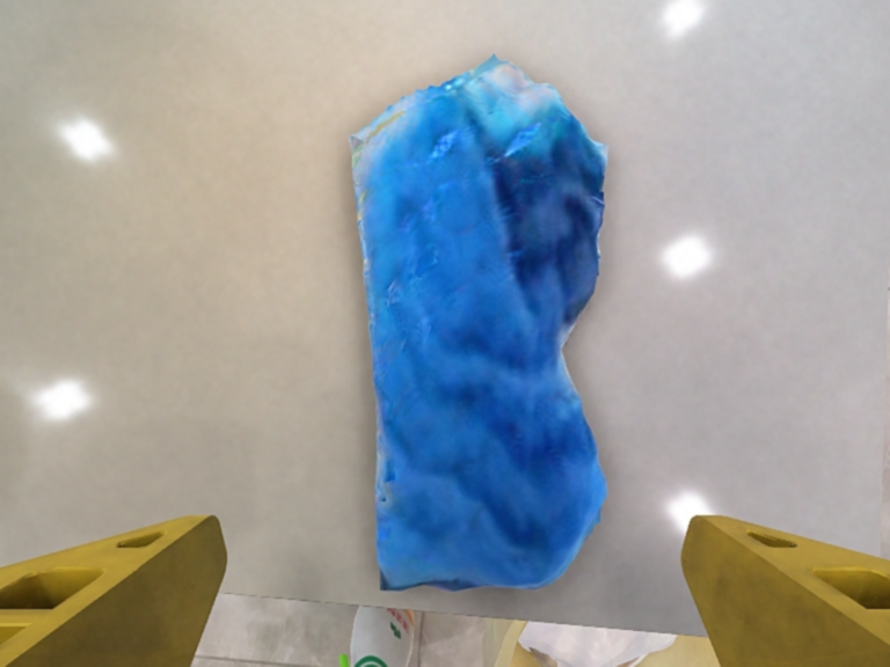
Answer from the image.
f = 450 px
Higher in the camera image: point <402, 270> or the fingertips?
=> Point <402, 270> is higher in the camera image.
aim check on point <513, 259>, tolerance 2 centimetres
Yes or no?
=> no
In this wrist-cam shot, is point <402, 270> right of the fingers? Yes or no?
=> no
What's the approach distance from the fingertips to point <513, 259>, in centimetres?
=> About 6.7 centimetres.
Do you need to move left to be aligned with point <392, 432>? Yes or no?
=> yes
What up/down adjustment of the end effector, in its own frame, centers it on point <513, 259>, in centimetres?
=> It's 4.2 centimetres up in the gripper's frame.
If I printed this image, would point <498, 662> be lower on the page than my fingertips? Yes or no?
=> Yes.
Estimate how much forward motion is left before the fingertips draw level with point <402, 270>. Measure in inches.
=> About 2.9 inches, forward only.
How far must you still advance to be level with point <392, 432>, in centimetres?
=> Point <392, 432> is 4.9 centimetres ahead.
